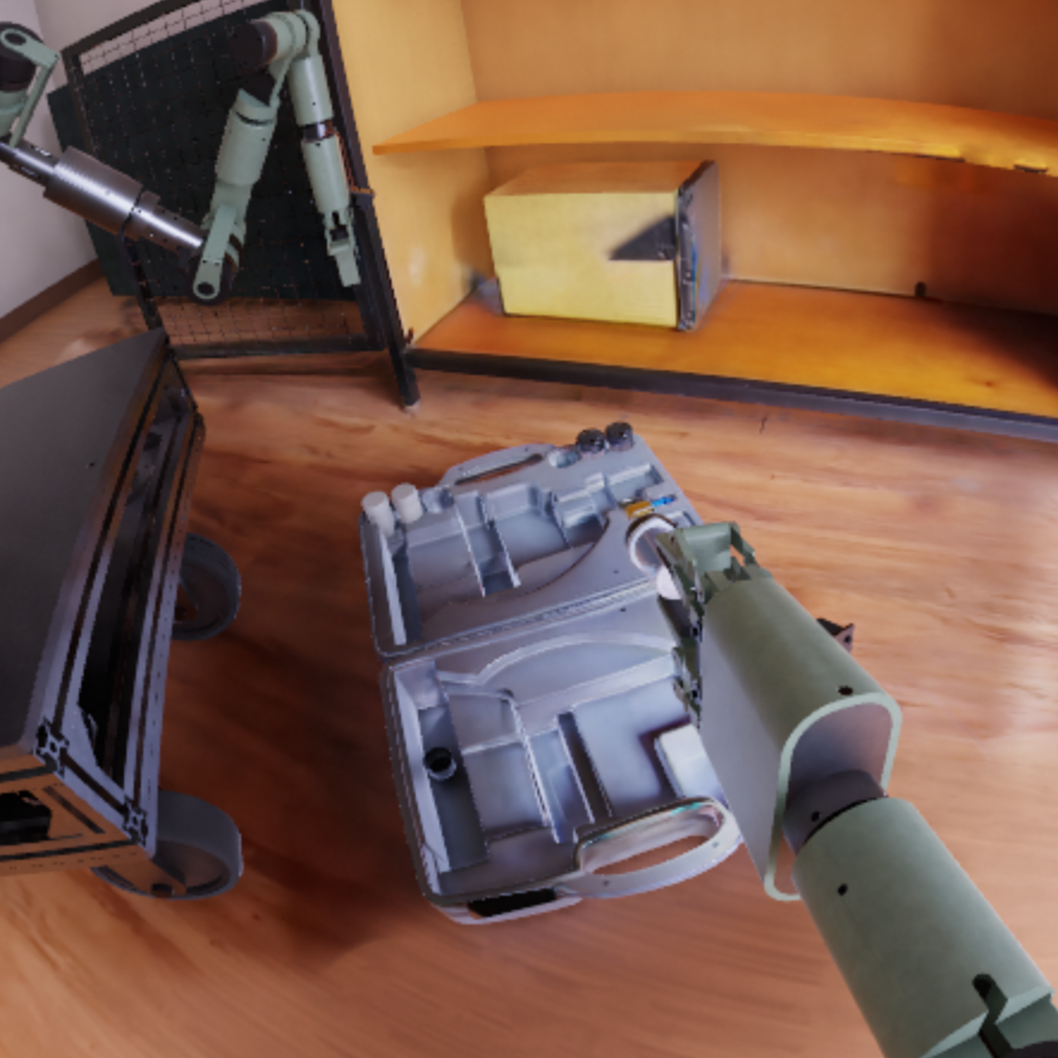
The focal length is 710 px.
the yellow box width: 0.373 m
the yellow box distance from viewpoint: 1.015 m
